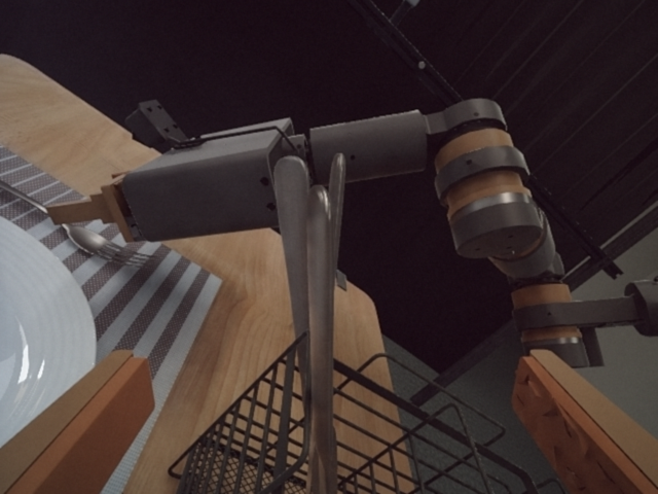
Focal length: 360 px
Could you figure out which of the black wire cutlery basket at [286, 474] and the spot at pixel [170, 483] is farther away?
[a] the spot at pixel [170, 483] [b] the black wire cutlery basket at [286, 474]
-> [a]
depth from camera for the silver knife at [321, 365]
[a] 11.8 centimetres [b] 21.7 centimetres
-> [a]
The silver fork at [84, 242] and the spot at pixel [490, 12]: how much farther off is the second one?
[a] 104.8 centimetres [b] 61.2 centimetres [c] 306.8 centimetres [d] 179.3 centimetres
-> [a]
